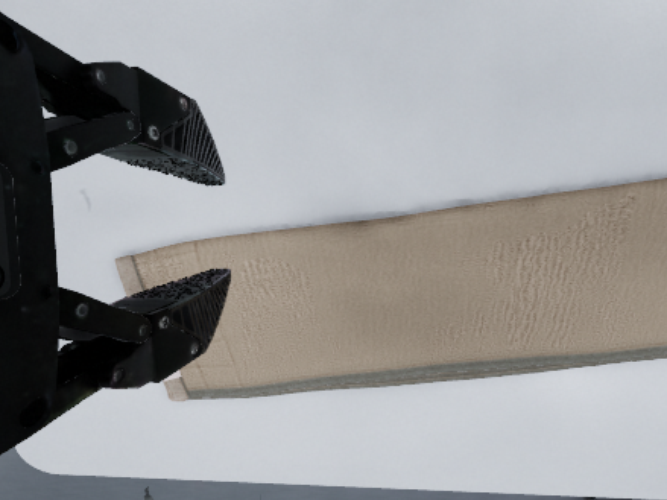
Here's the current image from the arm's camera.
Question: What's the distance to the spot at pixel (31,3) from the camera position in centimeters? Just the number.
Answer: 25.2

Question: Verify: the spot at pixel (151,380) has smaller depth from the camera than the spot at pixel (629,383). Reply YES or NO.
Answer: YES.

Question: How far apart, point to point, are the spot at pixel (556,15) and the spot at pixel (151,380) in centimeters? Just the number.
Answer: 31.4

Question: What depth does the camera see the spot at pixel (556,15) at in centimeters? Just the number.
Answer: 23.7

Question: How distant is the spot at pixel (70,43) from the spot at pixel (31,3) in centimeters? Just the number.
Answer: 3.2

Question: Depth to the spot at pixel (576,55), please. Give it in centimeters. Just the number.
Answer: 24.4

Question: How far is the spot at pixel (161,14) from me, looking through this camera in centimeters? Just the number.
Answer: 25.0

